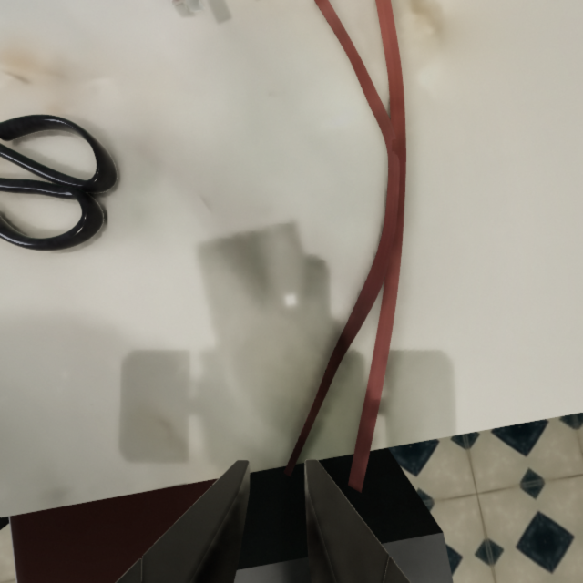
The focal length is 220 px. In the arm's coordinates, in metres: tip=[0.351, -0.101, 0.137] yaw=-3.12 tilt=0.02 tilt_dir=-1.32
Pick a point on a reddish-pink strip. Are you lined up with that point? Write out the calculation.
Reddish-pink strip: at (364, 437)
Where the gripper would land: (284, 393)
Error right in the picture: about 0.048 m
Error up in the picture: about -0.025 m
Picture right, in the arm's axes = (cos(yaw), sin(yaw)) = (cos(-3.12), sin(-3.12)) = (-1.000, -0.022)
Picture up, in the arm's axes = (-sin(yaw), cos(yaw)) = (0.022, -1.000)
Move = error right * picture right + error up * picture up = 0.048 * (-1.000, -0.022) + (-0.025) * (0.022, -1.000) = (-0.049, 0.024) m
Goal = tip + move = (0.351, -0.101) + (-0.049, 0.024) = (0.302, -0.077) m
Distance to move = sqrt((-0.049)^2 + 0.024^2) = 0.055 m
Lined up (within 0.02 m)? 0.055 >= 0.02, so no
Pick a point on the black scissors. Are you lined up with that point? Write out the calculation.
Black scissors: at (31, 125)
Where the gripper would land: (284, 393)
Error right in the picture: about -0.154 m
Error up in the picture: about 0.165 m
Picture right, in the arm's axes = (cos(yaw), sin(yaw)) = (cos(-3.12), sin(-3.12)) = (-1.000, -0.022)
Picture up, in the arm's axes = (-sin(yaw), cos(yaw)) = (0.022, -1.000)
Move = error right * picture right + error up * picture up = -0.154 * (-1.000, -0.022) + 0.165 * (0.022, -1.000) = (0.158, -0.162) m
Goal = tip + move = (0.351, -0.101) + (0.158, -0.162) = (0.509, -0.263) m
Distance to move = sqrt(0.158^2 + (-0.162)^2) = 0.226 m
Lined up (within 0.02 m)? 0.226 >= 0.02, so no
